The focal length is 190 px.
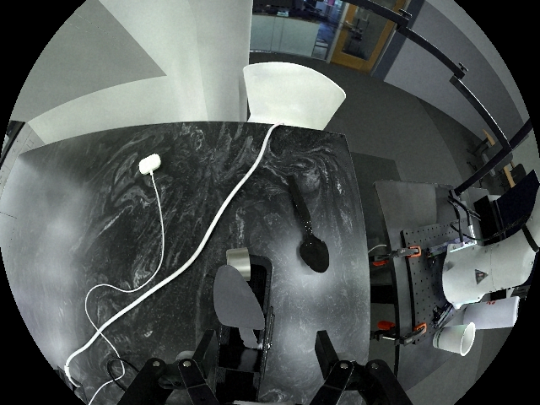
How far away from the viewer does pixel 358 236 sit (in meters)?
0.390

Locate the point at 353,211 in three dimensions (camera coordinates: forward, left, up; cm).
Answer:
(41.4, -19.8, -2.1)

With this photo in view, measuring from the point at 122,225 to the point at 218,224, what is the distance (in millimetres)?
234

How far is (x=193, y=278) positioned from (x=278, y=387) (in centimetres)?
28.4

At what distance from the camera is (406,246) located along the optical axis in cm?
36.5

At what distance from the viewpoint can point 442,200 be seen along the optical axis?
1.520 feet

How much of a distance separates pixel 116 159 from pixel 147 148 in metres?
0.109

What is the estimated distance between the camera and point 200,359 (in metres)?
0.082

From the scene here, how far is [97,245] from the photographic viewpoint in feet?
1.005

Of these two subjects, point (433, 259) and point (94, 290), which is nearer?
point (94, 290)

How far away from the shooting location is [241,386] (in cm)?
22.8

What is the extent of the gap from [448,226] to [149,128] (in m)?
0.976

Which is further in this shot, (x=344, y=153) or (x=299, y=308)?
(x=344, y=153)

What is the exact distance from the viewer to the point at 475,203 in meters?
0.476

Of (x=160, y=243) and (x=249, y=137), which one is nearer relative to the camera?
(x=160, y=243)

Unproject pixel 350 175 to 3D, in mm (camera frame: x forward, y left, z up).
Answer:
(456, -210, 71)

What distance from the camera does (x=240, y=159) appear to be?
436 millimetres
